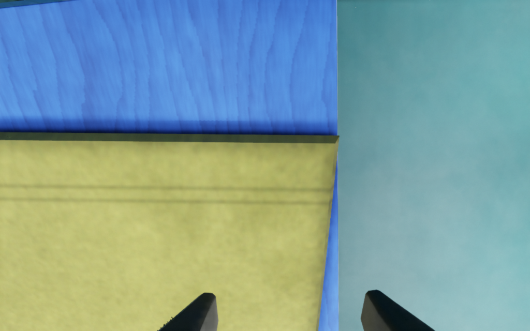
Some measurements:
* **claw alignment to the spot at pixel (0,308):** Left: 3.7 inches, down: 1.0 inches
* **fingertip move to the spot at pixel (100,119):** Left: 1.9 inches, up: 1.6 inches, forward: 0.8 inches
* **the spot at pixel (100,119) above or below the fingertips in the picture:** Above
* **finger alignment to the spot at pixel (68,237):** Left: 2.5 inches, up: 0.2 inches
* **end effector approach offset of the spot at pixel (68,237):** 0.6 inches
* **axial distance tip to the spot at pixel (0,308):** 0.6 inches
